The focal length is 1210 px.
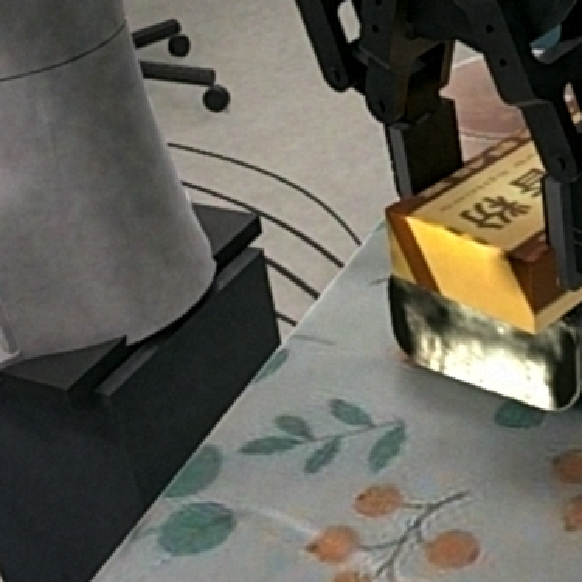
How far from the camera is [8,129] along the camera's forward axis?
0.55m

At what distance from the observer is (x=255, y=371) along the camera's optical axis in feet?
2.27

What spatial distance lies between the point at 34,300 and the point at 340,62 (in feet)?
0.90

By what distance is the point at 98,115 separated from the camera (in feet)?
1.86

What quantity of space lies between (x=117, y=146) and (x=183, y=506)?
0.584 feet

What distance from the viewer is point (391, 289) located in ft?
1.78

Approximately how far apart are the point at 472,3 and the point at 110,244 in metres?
0.33

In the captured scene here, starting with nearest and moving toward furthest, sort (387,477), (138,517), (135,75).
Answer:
(387,477) → (135,75) → (138,517)

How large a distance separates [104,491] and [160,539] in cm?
14.9

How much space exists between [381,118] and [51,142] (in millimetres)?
243

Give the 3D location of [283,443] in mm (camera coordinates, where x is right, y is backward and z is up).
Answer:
(-3, -530, -67)

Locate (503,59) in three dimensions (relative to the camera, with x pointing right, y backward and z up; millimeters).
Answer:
(53, -300, 57)

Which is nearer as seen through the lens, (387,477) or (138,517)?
(387,477)

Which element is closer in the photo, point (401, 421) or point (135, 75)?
point (401, 421)

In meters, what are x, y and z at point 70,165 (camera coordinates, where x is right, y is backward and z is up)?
(-0.101, -0.567, 0.058)

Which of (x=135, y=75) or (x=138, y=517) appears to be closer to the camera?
(x=135, y=75)

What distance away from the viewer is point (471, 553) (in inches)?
17.97

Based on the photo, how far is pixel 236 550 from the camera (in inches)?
18.84

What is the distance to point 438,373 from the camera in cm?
55.5

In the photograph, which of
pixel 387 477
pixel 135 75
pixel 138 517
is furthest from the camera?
pixel 138 517

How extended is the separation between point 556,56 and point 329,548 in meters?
0.24

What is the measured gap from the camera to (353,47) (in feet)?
1.19

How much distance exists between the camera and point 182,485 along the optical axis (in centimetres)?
51.7
